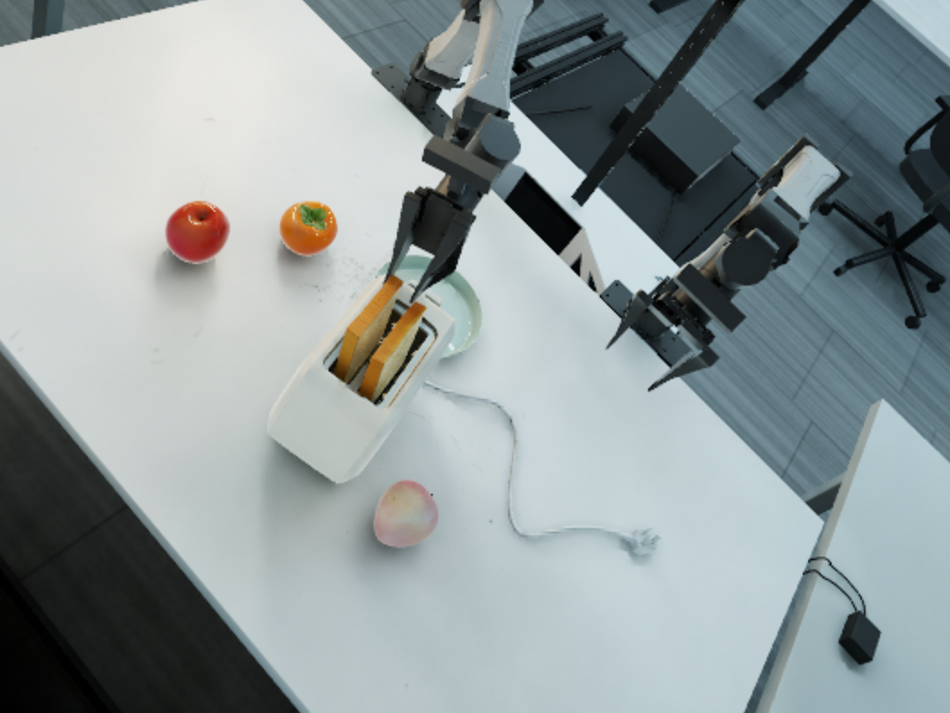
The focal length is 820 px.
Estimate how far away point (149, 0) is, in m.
2.476
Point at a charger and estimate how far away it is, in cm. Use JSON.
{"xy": [866, 636], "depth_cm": 122.5}
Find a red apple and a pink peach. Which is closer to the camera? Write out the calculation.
Red apple: at (184, 230), depth ≈ 107.5 cm
Pink peach: at (401, 512), depth ≈ 97.7 cm
Comparison: 97.7 < 107.5
Closer to the camera: pink peach
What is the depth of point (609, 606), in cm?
110.4
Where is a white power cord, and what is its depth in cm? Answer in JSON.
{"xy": [647, 543], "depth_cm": 116.3}
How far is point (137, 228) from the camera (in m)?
1.121
